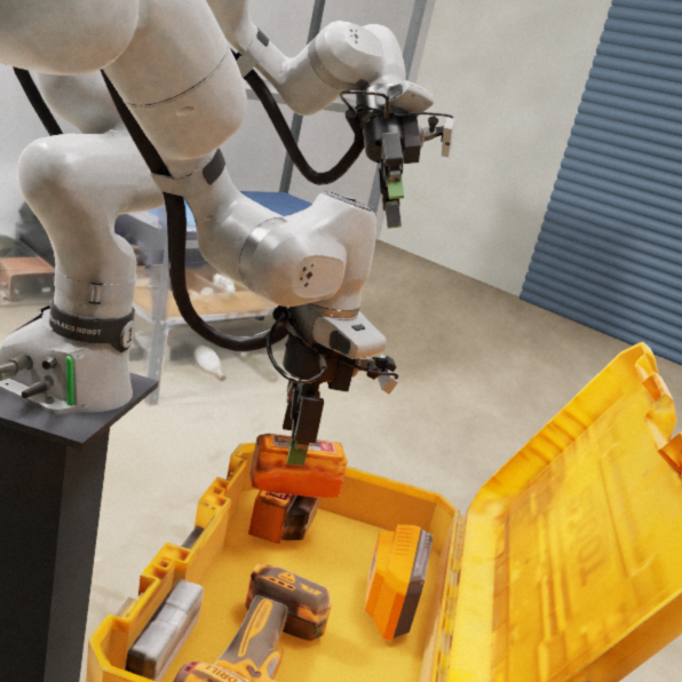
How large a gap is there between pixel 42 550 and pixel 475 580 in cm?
67.1

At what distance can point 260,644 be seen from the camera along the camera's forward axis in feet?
2.64

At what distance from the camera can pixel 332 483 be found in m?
1.04

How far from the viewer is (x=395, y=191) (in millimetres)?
1176

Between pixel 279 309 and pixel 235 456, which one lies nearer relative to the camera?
pixel 279 309

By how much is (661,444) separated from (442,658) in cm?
31.9

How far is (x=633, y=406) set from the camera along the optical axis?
940 millimetres

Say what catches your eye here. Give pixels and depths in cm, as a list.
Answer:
- battery pack [288,513]: 102.5 cm
- orange battery charger [387,600]: 90.2 cm
- cordless drill [294,608]: 87.0 cm

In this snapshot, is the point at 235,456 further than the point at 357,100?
No

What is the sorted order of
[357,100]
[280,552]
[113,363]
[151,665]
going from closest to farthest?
1. [151,665]
2. [280,552]
3. [113,363]
4. [357,100]

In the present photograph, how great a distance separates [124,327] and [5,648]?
23.52 inches

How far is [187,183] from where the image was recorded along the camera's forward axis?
2.778 feet

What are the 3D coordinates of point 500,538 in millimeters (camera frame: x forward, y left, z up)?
(1005, -211, -261)

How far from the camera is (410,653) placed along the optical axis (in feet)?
2.98

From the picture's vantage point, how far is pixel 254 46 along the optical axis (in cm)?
124.3

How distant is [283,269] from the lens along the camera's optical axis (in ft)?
2.75

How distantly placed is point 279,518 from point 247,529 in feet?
0.23

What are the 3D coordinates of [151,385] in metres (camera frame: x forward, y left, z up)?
(1.234, 0.307, -0.071)
